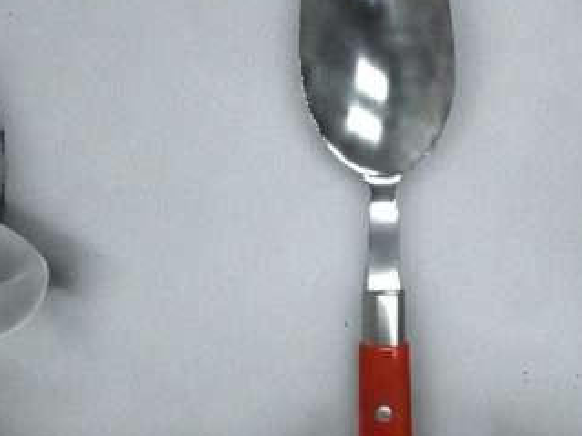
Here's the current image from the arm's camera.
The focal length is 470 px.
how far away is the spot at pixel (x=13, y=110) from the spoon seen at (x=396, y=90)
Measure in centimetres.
I'd say 10.7 cm.

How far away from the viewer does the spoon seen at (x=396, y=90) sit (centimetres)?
Approximately 13.0 cm.

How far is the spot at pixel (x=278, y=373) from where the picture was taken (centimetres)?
Looks like 14.3 cm.

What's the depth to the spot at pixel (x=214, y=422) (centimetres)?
Depth: 14.9 cm.

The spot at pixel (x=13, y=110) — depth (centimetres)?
Depth: 16.5 cm.

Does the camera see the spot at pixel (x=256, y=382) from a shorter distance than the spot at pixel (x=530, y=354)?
Nope

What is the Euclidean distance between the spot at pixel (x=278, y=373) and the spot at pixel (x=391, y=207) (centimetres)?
Approximately 6.0 cm.

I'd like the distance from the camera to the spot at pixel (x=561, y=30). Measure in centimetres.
That's 11.8 cm.

